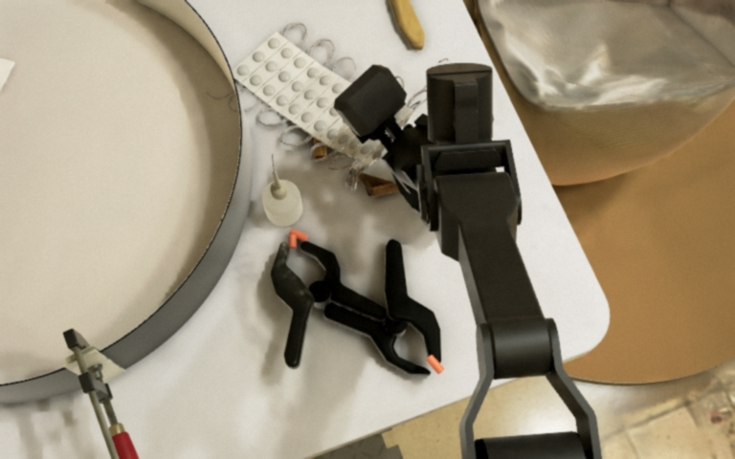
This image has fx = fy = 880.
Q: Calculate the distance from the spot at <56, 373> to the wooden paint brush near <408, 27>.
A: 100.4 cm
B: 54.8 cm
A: B
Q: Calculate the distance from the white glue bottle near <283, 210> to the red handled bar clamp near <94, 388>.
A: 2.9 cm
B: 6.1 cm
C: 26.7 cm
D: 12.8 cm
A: C
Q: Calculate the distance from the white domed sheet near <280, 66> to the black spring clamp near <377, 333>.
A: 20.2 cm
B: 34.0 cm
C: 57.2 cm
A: B
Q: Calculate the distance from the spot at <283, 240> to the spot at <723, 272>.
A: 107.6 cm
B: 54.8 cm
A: A
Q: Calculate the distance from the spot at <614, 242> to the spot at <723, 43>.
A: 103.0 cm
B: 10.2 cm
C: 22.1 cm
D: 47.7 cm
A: D
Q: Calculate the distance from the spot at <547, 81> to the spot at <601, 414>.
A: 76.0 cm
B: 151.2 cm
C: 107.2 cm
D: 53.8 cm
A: A
